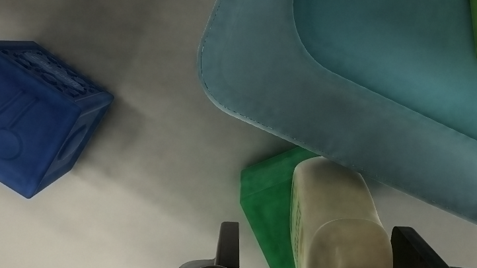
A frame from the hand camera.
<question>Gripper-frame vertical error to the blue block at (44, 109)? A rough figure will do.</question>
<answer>4 centimetres up.</answer>
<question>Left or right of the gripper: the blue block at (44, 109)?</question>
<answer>Left.</answer>
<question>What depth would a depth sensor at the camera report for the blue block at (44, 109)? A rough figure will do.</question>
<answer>20 centimetres.</answer>
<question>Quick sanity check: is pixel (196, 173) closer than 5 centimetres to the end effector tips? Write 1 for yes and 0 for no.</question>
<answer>0</answer>
